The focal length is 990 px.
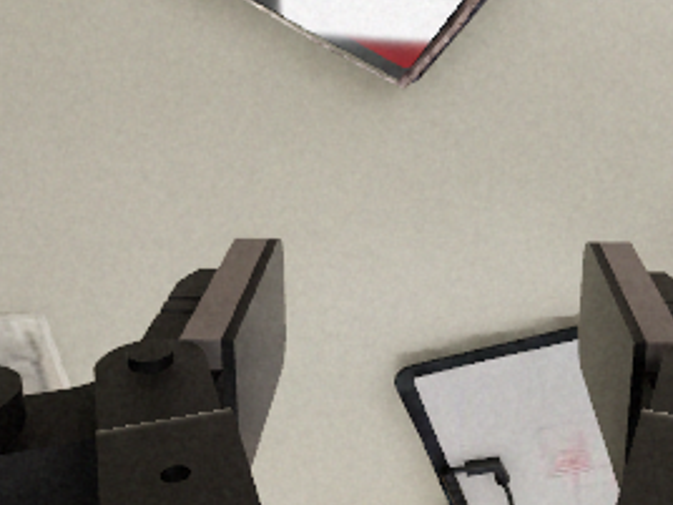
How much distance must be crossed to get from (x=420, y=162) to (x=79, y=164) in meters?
0.113

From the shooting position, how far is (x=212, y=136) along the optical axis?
0.331 meters

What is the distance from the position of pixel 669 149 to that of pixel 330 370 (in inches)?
6.43

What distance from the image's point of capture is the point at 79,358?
1.334 feet

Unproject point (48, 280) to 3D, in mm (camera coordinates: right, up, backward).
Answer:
(-102, -9, -378)

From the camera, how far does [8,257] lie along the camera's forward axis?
1.218 feet

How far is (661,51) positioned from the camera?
301 millimetres

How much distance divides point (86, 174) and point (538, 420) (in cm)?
20.6

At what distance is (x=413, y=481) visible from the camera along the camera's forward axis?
45.9 cm

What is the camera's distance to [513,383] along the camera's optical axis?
0.399 metres

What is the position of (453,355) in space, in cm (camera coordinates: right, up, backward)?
(4.7, -4.0, -39.3)

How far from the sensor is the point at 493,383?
0.399 meters

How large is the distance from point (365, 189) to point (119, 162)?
0.268 feet

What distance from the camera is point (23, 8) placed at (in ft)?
0.991

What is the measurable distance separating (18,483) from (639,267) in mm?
84

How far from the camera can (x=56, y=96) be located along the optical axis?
1.060ft

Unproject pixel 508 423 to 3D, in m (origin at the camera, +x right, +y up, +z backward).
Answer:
(0.073, -0.071, -0.417)
